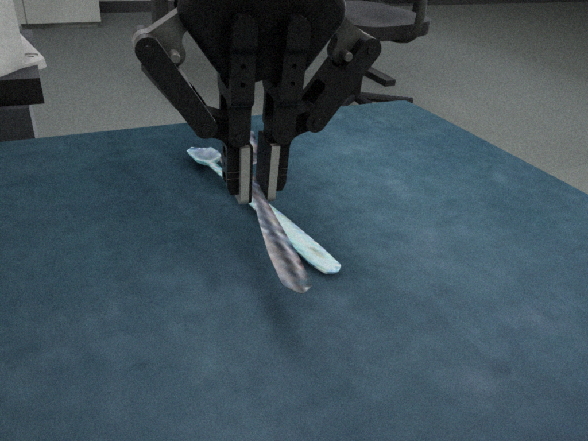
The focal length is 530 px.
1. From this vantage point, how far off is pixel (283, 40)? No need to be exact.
10 inches
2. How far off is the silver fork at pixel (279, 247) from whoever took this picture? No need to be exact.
11 inches
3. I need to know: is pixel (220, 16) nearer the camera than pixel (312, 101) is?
yes
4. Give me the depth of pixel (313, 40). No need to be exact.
10 inches
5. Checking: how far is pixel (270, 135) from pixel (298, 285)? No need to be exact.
4 inches
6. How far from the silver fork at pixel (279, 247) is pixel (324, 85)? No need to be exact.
4 inches
